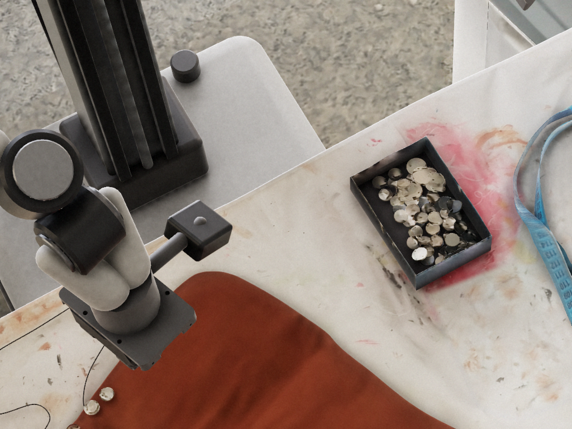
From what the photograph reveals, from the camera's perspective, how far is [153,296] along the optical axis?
1.445 metres

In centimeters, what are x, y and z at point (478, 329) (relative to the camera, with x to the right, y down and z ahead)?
(17.3, 10.3, 160.4)

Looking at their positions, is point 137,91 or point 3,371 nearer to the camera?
point 3,371

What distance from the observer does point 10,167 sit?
1334mm

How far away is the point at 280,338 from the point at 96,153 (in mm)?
796

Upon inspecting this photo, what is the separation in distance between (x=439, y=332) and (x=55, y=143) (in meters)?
0.438

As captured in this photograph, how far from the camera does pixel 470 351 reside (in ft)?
5.232

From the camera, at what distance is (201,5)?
276.3cm

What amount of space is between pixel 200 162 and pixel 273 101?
0.501 feet

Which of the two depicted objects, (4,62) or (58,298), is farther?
(4,62)

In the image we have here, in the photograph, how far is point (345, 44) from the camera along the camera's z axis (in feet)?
8.893

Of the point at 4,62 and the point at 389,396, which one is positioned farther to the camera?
the point at 4,62

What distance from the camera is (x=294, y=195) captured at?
1.679 meters

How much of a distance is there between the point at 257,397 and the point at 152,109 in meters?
0.714

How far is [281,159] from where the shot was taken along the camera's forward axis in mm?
2411

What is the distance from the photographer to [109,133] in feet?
7.233

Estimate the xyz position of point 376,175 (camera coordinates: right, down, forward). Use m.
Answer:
(0.085, -0.037, 1.677)

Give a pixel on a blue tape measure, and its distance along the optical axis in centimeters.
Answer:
(562, 275), 161.1 centimeters
